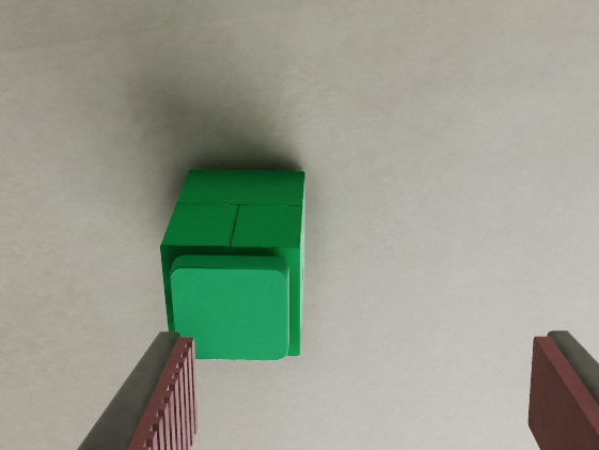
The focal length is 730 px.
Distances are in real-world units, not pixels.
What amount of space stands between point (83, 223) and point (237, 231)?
0.06 metres

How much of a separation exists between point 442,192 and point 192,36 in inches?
3.10

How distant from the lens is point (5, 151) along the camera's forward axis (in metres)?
0.20

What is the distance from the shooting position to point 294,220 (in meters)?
0.18

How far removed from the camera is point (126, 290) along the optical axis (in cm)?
22.2

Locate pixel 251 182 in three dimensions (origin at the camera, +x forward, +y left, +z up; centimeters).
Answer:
(19.3, 1.3, 1.1)

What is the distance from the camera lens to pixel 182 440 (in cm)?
13.3

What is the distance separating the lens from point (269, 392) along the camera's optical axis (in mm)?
241

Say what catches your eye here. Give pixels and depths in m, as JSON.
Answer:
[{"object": "green cube", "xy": [239, 290], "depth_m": 0.167}]

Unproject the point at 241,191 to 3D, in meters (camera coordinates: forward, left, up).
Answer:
(0.189, 0.015, 0.009)

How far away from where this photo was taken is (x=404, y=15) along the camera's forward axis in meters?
0.18

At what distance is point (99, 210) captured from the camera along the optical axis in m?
0.21

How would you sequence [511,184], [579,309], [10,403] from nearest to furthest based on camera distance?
1. [511,184]
2. [579,309]
3. [10,403]

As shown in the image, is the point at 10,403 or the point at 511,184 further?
the point at 10,403

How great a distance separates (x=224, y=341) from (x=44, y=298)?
77mm

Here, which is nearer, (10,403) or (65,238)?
(65,238)

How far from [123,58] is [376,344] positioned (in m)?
0.11

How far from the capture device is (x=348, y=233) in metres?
0.21
